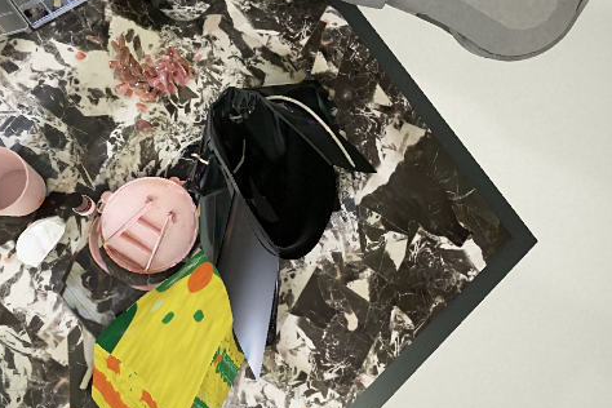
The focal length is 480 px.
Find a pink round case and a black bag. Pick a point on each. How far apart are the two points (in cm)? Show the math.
Pink round case: at (158, 235), depth: about 70.4 cm
Black bag: at (264, 132), depth: about 73.4 cm
Gap across the image: about 21.6 cm
Depth gap = 73.4 - 70.4 = 3.0 cm
Distance = sqrt(gap across the image^2 + depth gap^2) = sqrt(21.6^2 + 3.0^2) = 21.8 cm
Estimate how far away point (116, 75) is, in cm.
74.1
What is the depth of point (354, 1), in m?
0.513
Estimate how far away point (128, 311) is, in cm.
65.8
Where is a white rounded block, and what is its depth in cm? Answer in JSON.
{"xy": [38, 236], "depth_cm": 65.7}
